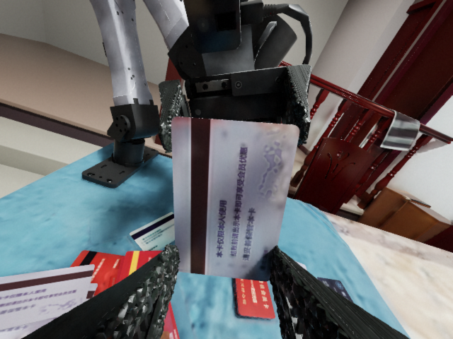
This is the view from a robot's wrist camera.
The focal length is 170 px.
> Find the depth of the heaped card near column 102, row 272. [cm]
The heaped card near column 102, row 272 sits 21.3 cm from the camera.
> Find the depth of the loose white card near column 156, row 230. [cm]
The loose white card near column 156, row 230 sits 29.1 cm from the camera.
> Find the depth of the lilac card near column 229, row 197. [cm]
The lilac card near column 229, row 197 sits 8.0 cm from the camera.
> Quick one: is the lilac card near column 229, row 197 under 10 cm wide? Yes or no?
yes
